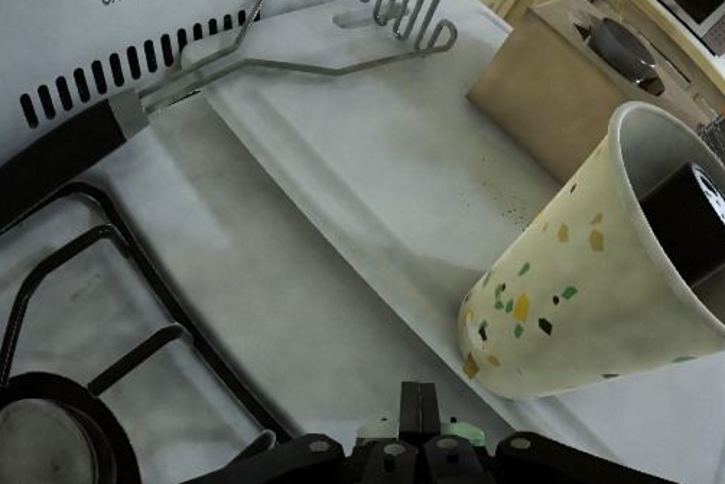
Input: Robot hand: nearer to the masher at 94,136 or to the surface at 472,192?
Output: surface at 472,192
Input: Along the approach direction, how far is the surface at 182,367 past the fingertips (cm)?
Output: 3.7
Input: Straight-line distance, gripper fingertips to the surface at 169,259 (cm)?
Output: 13.7
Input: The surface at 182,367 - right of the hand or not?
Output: No.
